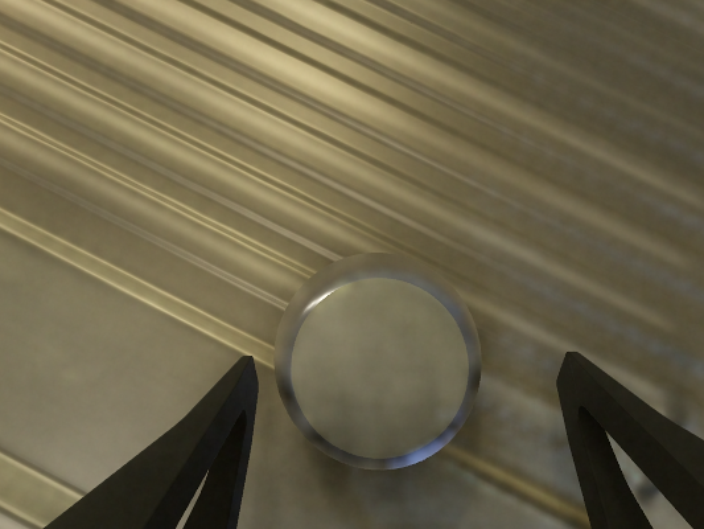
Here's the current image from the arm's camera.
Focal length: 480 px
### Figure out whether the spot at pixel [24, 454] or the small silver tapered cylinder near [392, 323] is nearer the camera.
The small silver tapered cylinder near [392, 323]

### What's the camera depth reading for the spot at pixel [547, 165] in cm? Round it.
Roughly 17 centimeters

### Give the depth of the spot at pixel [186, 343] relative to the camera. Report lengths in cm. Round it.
Roughly 16 centimeters

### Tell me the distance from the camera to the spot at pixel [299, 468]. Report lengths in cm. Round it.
Roughly 16 centimeters

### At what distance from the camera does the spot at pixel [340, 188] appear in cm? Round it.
Roughly 17 centimeters

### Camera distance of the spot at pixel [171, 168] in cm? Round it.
Roughly 17 centimeters

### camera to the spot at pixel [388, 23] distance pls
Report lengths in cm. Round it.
Roughly 18 centimeters

